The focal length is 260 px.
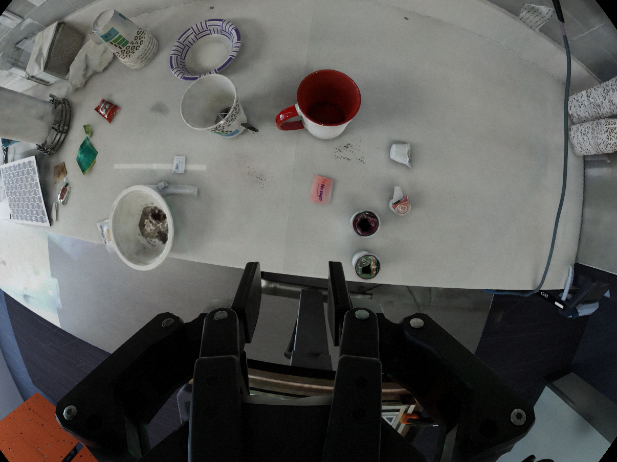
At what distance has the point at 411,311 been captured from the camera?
1359 millimetres

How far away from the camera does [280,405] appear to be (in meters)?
0.056

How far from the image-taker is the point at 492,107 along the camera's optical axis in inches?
16.20

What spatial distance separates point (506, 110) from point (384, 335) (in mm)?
613

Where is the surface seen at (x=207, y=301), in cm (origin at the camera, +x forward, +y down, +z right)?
(136.6, 40.5, -58.1)

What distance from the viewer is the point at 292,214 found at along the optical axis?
1.457 ft

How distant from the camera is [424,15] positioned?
38.8cm

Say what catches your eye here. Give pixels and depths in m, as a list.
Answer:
- green packet (89, 158): 0.426 m
- white bowl (139, 245): 0.443 m
- wire holder (58, 99): 0.372 m
- paper towel roll (40, 114): 0.329 m
- napkin dispenser (59, 73): 0.362 m

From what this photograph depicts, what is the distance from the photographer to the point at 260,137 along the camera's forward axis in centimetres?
42.9

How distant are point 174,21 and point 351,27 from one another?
40.0 cm

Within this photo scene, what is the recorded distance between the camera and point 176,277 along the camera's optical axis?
1.353 m

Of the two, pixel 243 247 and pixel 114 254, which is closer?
pixel 243 247

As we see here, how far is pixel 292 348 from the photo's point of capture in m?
0.774

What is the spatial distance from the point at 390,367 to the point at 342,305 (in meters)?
0.030

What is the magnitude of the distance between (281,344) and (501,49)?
1.615 metres

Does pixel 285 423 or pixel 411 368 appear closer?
pixel 285 423

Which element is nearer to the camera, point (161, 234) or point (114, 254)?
point (161, 234)

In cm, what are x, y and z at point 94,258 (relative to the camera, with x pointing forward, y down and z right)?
(135.2, 18.8, -148.7)
